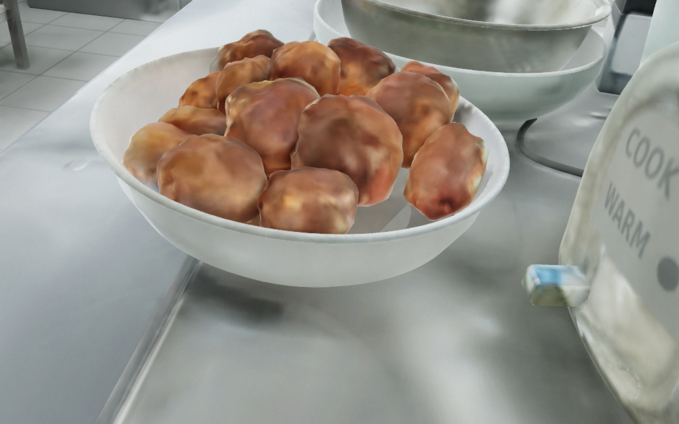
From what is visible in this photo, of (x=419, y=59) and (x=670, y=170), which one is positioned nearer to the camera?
(x=670, y=170)

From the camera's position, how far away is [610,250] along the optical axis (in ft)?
0.699

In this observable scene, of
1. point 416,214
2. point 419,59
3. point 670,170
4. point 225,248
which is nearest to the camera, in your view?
point 670,170

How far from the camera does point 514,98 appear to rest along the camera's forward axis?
41.9 centimetres

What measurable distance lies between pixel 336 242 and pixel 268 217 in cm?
3.3

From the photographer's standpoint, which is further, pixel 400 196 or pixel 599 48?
pixel 599 48

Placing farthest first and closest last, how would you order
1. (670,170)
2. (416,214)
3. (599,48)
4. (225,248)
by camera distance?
1. (599,48)
2. (416,214)
3. (225,248)
4. (670,170)

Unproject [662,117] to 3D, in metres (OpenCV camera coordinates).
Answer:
(0.097, -0.029, 0.189)

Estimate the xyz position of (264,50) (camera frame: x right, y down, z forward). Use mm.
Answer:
(-44, -94, 362)

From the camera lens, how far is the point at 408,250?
264 millimetres

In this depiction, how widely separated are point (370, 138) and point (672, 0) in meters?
0.123

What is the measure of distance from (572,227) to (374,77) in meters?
0.165

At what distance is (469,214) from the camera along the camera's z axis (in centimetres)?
26.6

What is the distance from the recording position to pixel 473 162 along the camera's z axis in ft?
0.968

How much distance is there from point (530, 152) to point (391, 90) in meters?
0.157

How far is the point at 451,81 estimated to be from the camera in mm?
340

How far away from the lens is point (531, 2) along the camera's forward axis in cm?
55.8

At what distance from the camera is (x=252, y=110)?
27.6cm

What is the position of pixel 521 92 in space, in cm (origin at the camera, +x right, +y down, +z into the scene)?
(12.1, -8.0, 41.6)

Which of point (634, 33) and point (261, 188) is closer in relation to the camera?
point (261, 188)

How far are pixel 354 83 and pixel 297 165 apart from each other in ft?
0.362

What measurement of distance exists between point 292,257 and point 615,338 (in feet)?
0.397

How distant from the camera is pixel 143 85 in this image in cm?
34.5
